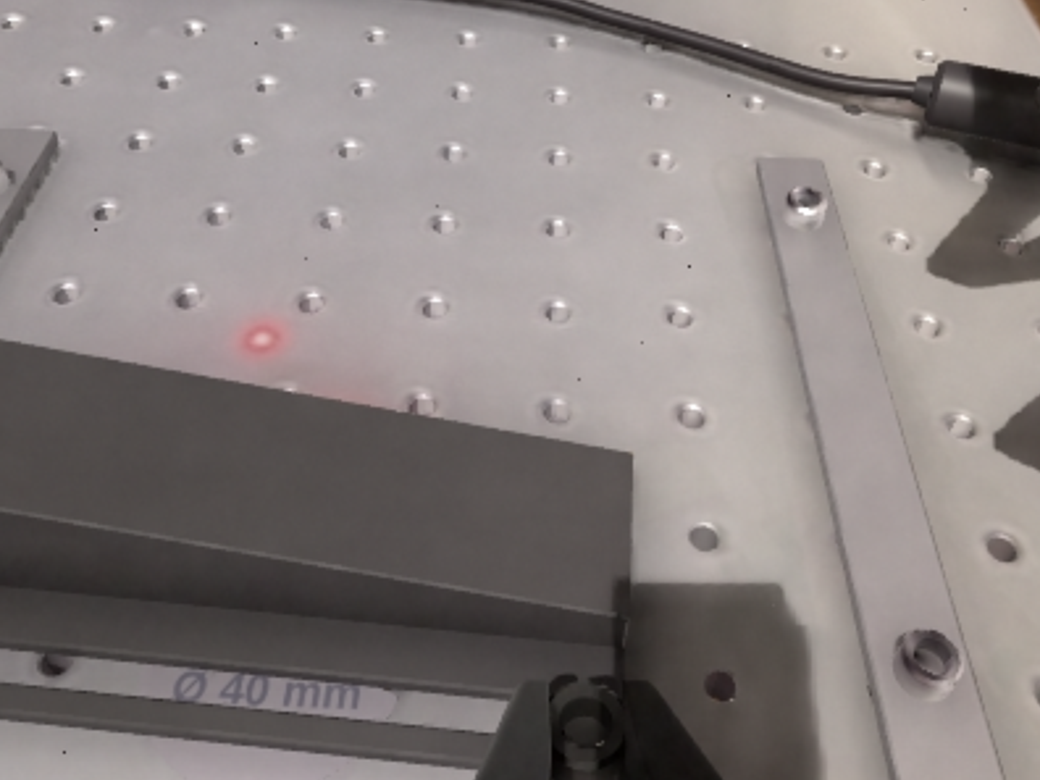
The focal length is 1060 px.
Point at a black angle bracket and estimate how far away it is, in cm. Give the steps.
Pixel: (166, 468)
Edges: (180, 737), (218, 378)
Span in the image = √((218 - 180)² + (737 - 378)²) = 361 px
Actual span ≈ 5.2 cm
Depth = focal length × actual span / span in the image = 1060 × 5.2 / 361 = 15.3 cm
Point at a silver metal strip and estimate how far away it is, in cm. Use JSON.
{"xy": [857, 411], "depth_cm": 19.3}
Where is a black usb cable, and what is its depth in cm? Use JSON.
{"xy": [1009, 93], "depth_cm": 24.7}
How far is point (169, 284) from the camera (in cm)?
21.9
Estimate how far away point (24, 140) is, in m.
0.24
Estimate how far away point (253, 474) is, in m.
0.16
